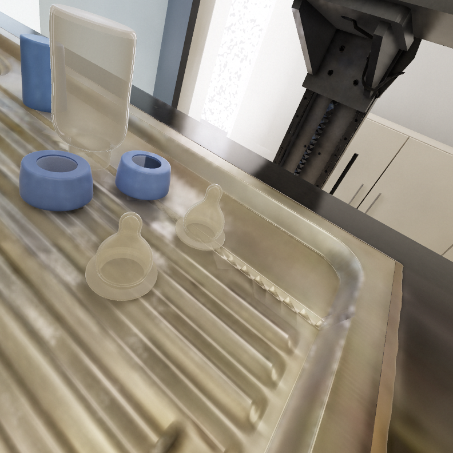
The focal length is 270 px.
How wide is the blue collar ring seen at (142, 182) where the fingers would close on it? Use a full sentence.
To grasp the blue collar ring seen at (142, 182), the gripper must open about 42 mm.
From the camera, how far is the blue collar ring seen at (142, 182)? Use a full sentence.
The distance from the camera to the blue collar ring seen at (142, 182) is 208 mm.
